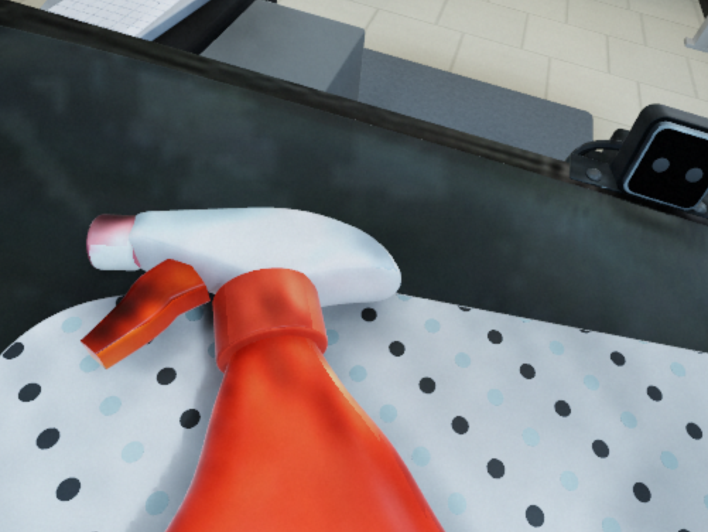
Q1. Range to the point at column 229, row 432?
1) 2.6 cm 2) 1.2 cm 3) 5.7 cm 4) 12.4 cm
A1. 4

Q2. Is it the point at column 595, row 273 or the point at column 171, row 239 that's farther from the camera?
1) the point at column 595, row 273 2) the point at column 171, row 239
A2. 1

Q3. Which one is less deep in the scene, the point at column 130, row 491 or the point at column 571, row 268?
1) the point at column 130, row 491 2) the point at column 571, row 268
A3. 1

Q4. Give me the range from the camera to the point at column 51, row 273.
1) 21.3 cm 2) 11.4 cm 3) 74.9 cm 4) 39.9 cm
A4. 1

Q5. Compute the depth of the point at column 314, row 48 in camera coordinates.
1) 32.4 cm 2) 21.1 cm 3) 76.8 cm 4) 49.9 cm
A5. 3

